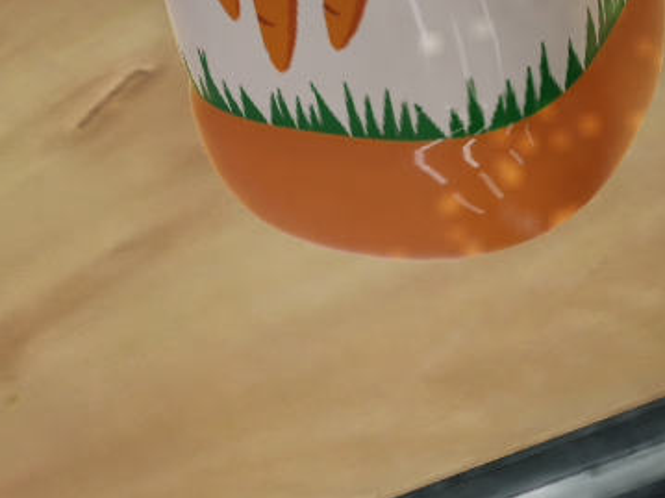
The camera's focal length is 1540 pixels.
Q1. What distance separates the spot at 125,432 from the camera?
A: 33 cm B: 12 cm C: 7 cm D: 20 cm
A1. A

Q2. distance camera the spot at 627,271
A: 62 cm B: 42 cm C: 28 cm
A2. C

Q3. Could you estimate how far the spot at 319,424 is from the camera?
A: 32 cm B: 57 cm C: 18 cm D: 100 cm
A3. A

